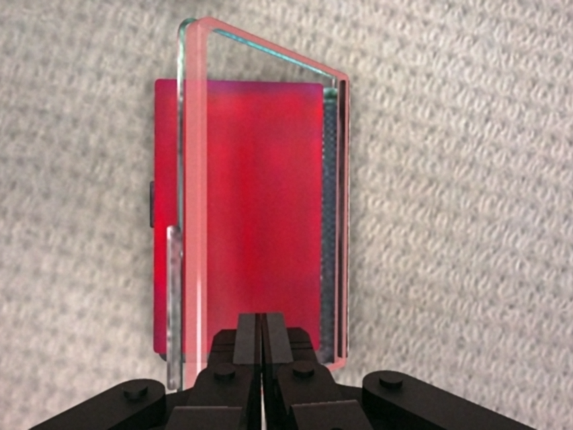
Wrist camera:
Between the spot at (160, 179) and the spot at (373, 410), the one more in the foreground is the spot at (373, 410).
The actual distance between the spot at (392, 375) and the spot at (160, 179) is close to 13.4 centimetres.
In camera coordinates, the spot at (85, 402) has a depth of 9.8 centimetres.
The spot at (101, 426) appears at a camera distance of 9.0 centimetres.
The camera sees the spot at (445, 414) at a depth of 9.4 centimetres.
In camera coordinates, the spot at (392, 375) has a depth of 10.6 centimetres.
